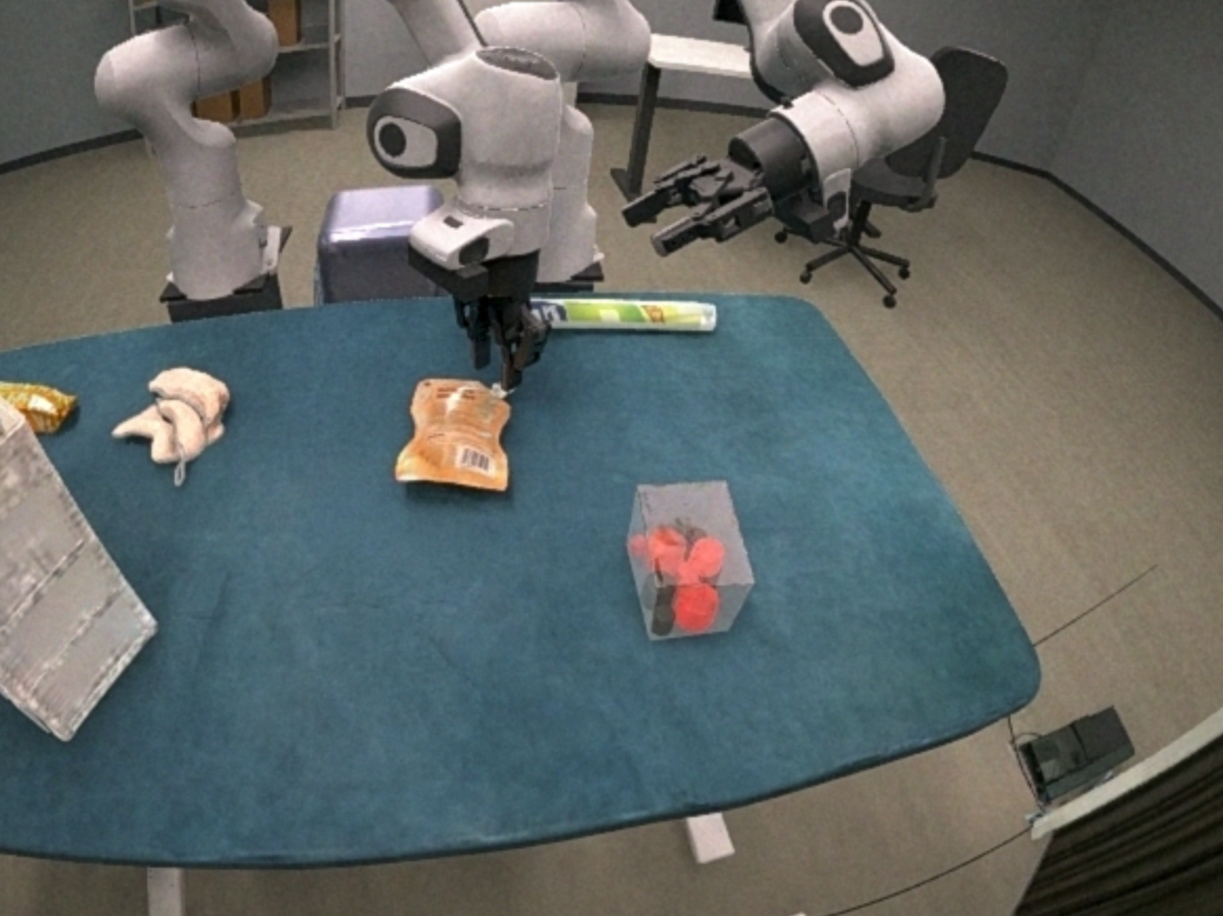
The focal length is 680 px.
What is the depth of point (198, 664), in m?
0.469
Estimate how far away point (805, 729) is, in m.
0.523
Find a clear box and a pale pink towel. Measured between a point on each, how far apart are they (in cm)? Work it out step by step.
Clear box: pixel (697, 578), depth ≈ 51.7 cm
Pale pink towel: pixel (182, 411), depth ≈ 62.5 cm
Gap across the image ≈ 56.8 cm
Depth gap = 62.5 - 51.7 = 10.8 cm
Straight-line distance = √(gap across the image² + depth gap²) = √(56.8² + 10.8²) = 57.8 cm
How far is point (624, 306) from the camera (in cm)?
84.7
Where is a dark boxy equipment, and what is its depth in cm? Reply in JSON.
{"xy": [1101, 733], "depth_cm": 135.1}
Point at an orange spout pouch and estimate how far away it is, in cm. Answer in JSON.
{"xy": [464, 430], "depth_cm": 65.2}
